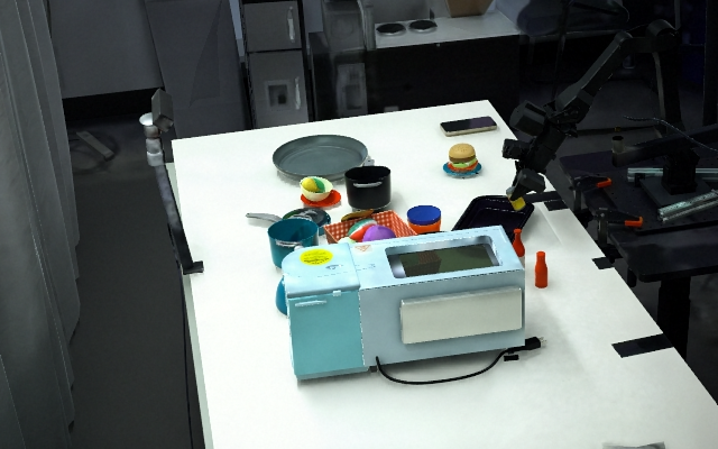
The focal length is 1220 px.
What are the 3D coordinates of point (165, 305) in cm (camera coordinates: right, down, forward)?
(-64.3, 27.0, 405.9)

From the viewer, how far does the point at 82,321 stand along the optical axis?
400.3 cm

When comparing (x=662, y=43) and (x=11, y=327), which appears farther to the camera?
(x=11, y=327)

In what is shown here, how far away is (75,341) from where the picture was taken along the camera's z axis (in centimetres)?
389.8

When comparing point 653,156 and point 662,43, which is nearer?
point 653,156

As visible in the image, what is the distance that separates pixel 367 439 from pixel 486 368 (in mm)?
300

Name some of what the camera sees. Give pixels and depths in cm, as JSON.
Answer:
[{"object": "black pot", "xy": [374, 186], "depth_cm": 291.6}, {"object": "small cream bowl", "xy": [328, 183], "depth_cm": 304.3}, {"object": "black phone", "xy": [484, 125], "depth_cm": 334.5}, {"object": "light blue toaster oven", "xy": [331, 283], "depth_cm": 227.1}]

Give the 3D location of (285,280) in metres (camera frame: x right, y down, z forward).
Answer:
(-0.138, 0.104, 2.295)

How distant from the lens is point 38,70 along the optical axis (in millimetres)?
3766

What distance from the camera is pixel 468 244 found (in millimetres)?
2418

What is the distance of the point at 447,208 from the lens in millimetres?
2961

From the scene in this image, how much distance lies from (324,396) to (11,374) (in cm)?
93.0

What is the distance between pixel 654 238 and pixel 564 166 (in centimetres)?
40.9

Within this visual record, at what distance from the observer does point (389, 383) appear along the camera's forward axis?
2341 mm

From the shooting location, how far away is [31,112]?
3.57 metres

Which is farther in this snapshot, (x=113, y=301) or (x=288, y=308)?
(x=113, y=301)

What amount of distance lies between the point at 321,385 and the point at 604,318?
60.3 centimetres

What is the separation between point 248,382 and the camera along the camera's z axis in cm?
237.1
